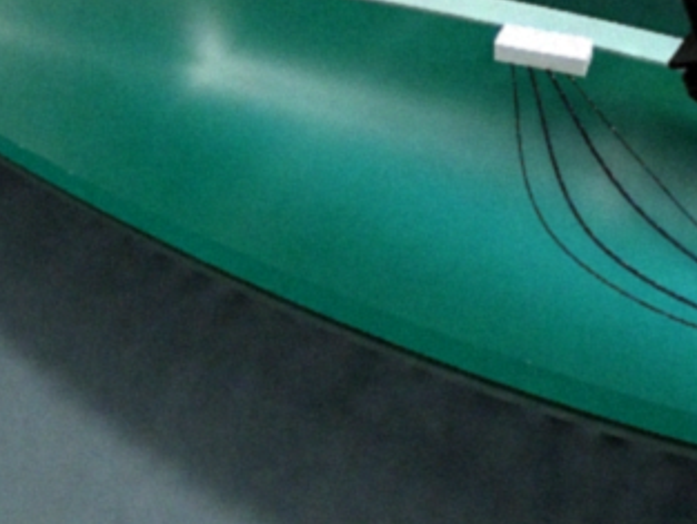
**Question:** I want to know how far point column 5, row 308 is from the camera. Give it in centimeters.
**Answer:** approximately 165cm

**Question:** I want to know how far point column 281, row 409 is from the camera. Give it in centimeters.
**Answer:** approximately 134cm

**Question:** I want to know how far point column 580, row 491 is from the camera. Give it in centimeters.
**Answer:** approximately 111cm

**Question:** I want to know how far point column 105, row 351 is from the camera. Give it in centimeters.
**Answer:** approximately 151cm

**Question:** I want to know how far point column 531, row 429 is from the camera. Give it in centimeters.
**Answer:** approximately 120cm

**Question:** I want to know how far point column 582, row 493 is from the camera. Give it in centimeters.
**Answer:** approximately 110cm

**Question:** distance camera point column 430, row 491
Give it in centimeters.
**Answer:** approximately 118cm

